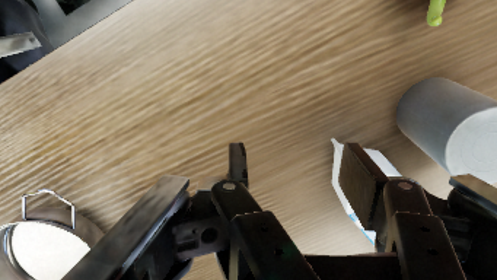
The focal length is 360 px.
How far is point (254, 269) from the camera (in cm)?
8.4
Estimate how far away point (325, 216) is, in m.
0.271
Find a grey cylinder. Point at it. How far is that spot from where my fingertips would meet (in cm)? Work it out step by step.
Where the fingertips would meet: at (291, 158), depth ≈ 16.7 cm
Grey cylinder: at (474, 149), depth ≈ 18.1 cm
Forward = object depth - fingertip depth = 18.1 - 16.7 = 1.4 cm
Right of the fingertips ≈ 9.5 cm
Down from the fingertips ≈ -0.4 cm
Total distance = √(forward² + right² + down²) = √(1.4² + 9.5² + (-0.4)²) = 9.6 cm
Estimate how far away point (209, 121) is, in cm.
24.6
